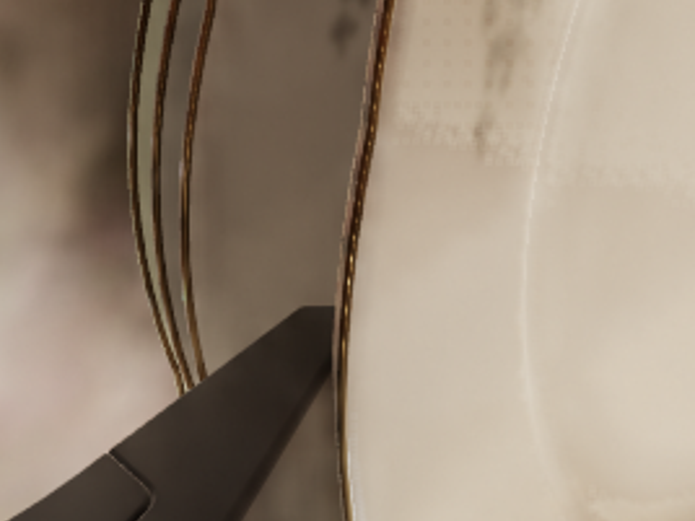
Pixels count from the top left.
distance from camera to the surface at (27,387):
6.3 in
range to the surface at (519,460):
4.9 in
sensor-to-surface at (182,330) distance:
5.2 in
farther of the surface at (610,120) and the surface at (68,514):
the surface at (610,120)
the surface at (309,40) distance to camera:
4.8 in
the surface at (138,351) depth:
6.6 in
